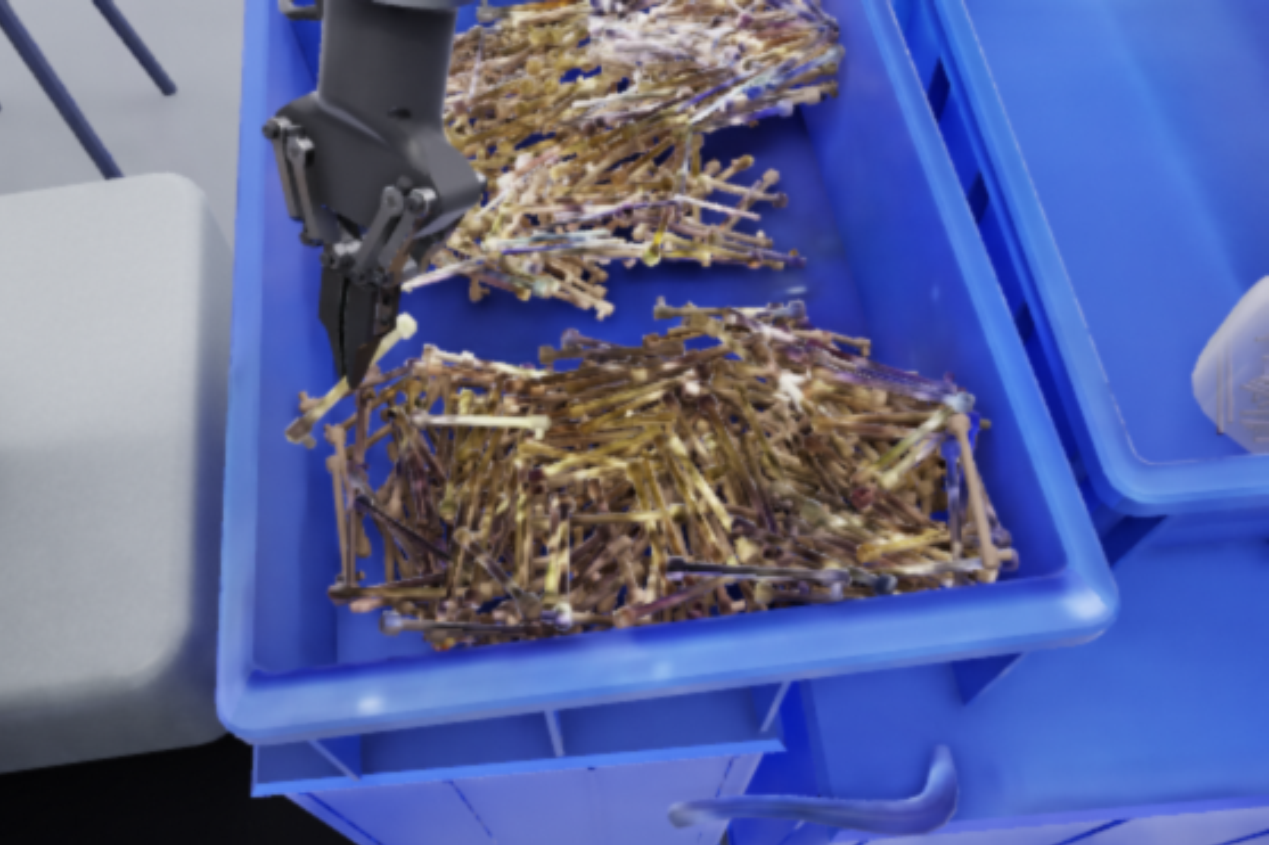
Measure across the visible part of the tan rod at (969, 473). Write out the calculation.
Actual size ≈ 8.2 cm
Edges: (952, 416), (999, 566)
Size in pixels = √((999 - 952)² + (566 - 416)²) = 157 px
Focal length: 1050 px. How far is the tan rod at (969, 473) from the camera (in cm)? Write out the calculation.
Distance = focal length · actual size / size in pixels = 1050 · 8.2 / 157 = 54.8 cm
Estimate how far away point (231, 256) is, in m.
1.202
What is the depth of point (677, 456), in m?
0.568
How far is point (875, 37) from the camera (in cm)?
64.7
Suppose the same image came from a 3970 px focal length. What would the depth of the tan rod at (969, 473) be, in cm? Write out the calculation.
Distance = focal length · actual size / size in pixels = 3970 · 8.2 / 157 = 207.4 cm
